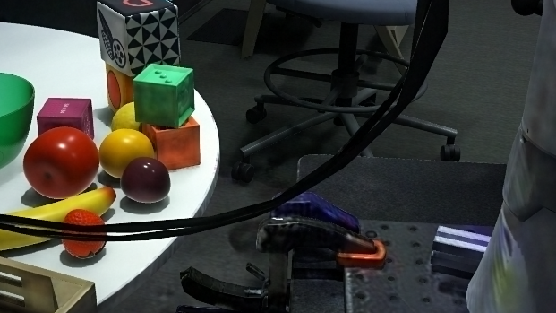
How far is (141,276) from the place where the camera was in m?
0.758

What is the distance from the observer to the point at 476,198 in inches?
31.22

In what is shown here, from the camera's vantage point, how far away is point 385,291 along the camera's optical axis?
2.087ft

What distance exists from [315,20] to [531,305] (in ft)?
5.857

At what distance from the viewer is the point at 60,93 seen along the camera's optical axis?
1124 millimetres

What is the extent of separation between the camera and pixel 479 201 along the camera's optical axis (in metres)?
0.788

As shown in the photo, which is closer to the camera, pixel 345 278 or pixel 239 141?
pixel 345 278

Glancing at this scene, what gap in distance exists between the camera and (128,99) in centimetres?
101.0

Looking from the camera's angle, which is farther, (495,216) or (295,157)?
(295,157)

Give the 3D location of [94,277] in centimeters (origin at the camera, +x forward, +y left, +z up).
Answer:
(74.6, 17.3, -11.4)

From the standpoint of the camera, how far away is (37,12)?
100.39 inches

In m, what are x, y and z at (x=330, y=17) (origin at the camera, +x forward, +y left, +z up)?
(2.113, -0.140, 0.368)

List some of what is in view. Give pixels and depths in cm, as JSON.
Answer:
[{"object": "green cube", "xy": [164, 91], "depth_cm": 89.7}, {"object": "dark purple plum", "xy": [150, 187], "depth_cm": 83.8}, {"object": "red apple", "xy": [68, 170], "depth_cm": 83.0}]

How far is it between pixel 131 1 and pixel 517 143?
61.2 centimetres

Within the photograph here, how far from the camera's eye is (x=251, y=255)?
6.774 feet

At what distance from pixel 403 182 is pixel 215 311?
231 millimetres

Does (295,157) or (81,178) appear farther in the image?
(295,157)

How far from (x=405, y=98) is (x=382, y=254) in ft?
1.066
